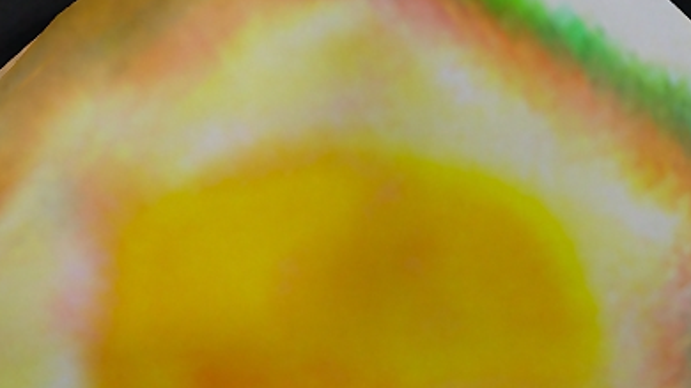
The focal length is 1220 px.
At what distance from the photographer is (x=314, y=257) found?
10.0cm

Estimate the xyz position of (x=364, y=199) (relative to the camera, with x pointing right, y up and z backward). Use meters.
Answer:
(0.002, 0.000, -0.099)

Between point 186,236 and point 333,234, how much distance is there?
12 millimetres

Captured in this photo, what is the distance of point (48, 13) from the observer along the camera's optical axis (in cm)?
17.3

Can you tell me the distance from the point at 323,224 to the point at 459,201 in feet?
0.037

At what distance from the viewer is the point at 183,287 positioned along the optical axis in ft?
0.328

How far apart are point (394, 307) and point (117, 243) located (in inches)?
0.91

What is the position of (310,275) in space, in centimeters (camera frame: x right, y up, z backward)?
(-0.3, -0.7, -10.0)

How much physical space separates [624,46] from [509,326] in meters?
0.025

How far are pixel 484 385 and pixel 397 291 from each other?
0.039ft

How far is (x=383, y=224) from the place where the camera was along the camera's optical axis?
9.9 cm

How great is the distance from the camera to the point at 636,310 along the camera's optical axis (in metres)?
0.104

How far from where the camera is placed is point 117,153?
9.7cm

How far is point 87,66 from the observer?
0.095 metres

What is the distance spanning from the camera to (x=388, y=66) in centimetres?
9.6

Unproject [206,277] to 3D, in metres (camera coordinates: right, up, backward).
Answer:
(-0.011, -0.007, -0.100)

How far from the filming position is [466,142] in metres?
0.098

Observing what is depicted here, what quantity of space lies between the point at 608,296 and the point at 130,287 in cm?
4.0
